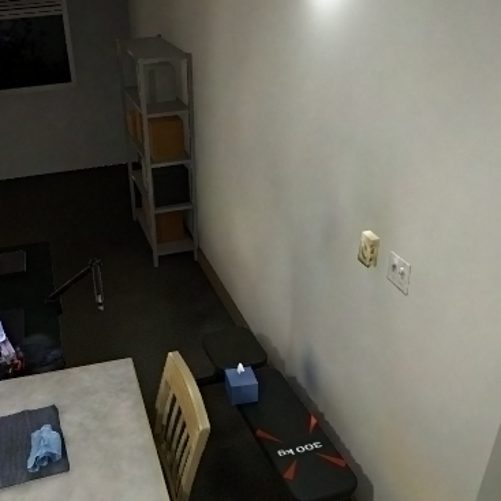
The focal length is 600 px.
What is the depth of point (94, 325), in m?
3.922
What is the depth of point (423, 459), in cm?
192.8
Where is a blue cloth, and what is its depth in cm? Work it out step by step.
Position in the image: (45, 444)
Edges: (44, 426), (44, 465)
Size in the image = 465 - 426 = 39 px
Real size ≈ 12.2 cm
Depth = focal length · real size / size in the image = 600 · 12.2 / 39 = 187.7 cm
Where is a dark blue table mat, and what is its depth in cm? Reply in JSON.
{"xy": [0, 442], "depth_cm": 199.4}
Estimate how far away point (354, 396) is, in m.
2.354
